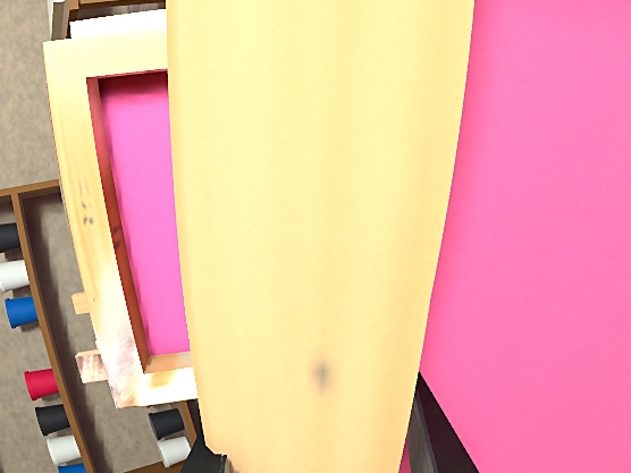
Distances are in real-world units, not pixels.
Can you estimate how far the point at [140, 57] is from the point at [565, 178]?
About 359 mm.
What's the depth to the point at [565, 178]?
About 99 mm.
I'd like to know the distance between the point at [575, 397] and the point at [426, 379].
About 50 mm.
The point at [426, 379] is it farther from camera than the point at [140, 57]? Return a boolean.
False
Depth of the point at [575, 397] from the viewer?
About 132 mm.
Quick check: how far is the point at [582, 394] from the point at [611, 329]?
About 22 mm.
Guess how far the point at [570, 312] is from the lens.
About 116 mm.
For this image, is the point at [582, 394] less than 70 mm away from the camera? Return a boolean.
False
